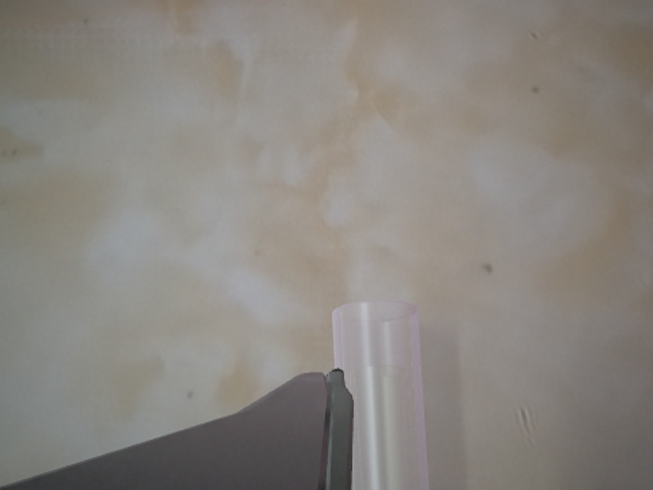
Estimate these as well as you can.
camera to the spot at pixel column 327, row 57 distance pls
18.0 cm, roughly.
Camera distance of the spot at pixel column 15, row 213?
I'd say 16.6 cm.
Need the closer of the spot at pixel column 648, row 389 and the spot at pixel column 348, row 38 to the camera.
Should be the spot at pixel column 648, row 389.
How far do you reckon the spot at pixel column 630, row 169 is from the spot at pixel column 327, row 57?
About 6.5 cm apart.
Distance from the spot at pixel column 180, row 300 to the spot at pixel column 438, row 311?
Roughly 4.8 cm in a straight line.
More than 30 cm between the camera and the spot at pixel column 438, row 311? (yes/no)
No.
